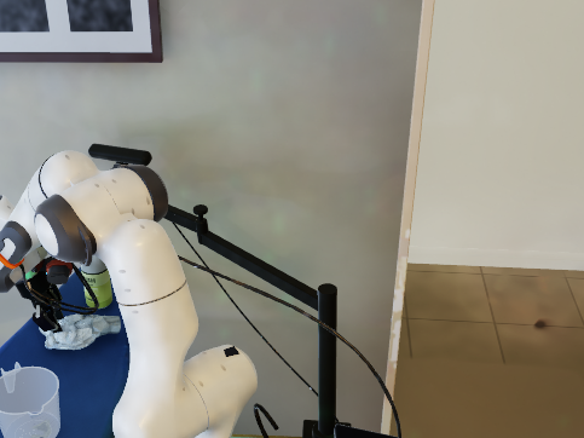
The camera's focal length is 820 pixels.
[INFO] camera depth of the clear plastic measuring jug at (18, 388) (meters): 1.57
[INFO] lens-to-crumpled grey cloth at (90, 327) distance (meters): 1.75
[INFO] depth of the point at (175, 184) (meters): 1.99
[INFO] range to the point at (98, 427) (meters): 1.59
[INFO] the point at (360, 238) to the crumpled grey cloth at (90, 327) straight line (meters): 0.70
[INFO] 3D dist the point at (180, 282) to the clear plastic measuring jug at (18, 388) (meters): 0.58
[INFO] camera range to the point at (288, 184) (meters): 1.98
[INFO] straight-line distance the point at (288, 184) to the point at (55, 156) (meters): 0.79
